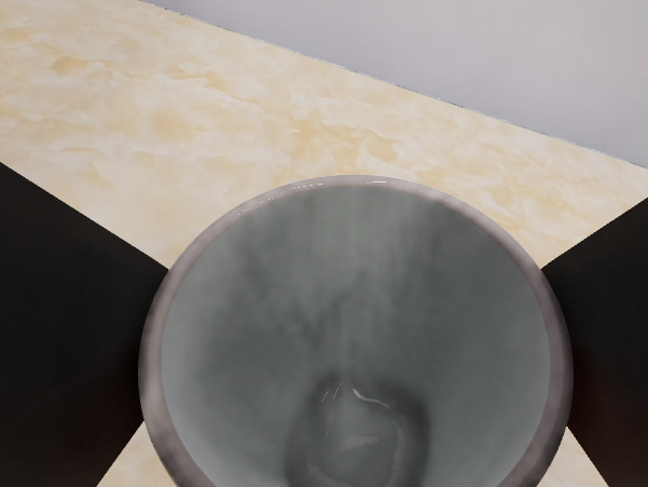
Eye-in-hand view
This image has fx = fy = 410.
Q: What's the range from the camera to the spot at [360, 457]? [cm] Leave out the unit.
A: 12.5
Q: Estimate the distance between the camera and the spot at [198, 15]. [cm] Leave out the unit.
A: 35.5
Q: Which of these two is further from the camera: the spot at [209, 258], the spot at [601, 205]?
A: spot at [601, 205]
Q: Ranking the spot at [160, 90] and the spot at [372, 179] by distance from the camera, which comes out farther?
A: spot at [160, 90]
